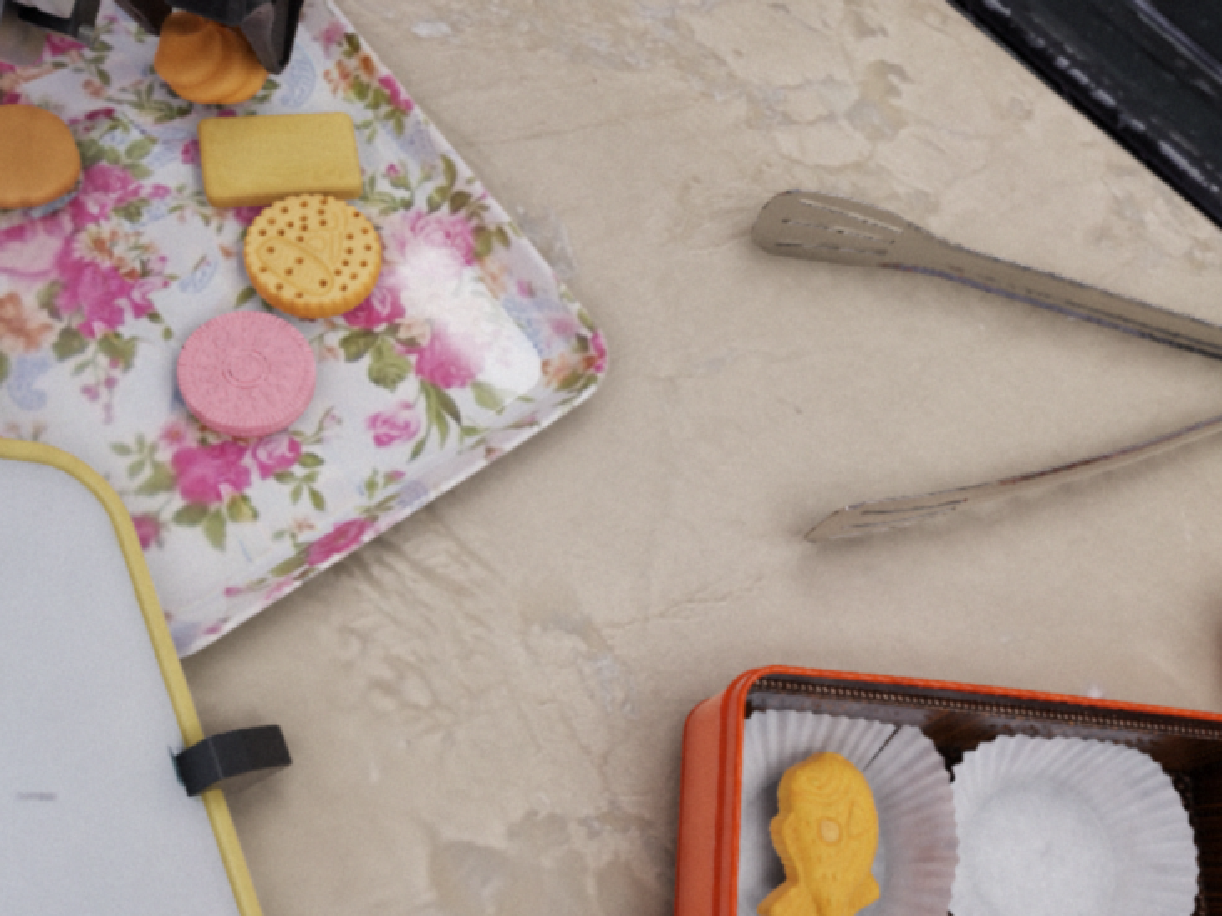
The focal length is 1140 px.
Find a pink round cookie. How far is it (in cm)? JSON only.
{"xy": [229, 395], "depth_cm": 38.6}
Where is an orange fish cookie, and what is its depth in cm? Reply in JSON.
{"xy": [826, 806], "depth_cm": 36.1}
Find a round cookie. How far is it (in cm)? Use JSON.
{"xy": [310, 239], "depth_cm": 41.2}
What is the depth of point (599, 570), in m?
0.404
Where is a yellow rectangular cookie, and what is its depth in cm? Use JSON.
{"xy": [244, 162], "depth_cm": 42.2}
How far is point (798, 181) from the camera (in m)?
0.487
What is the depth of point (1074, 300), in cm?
47.6
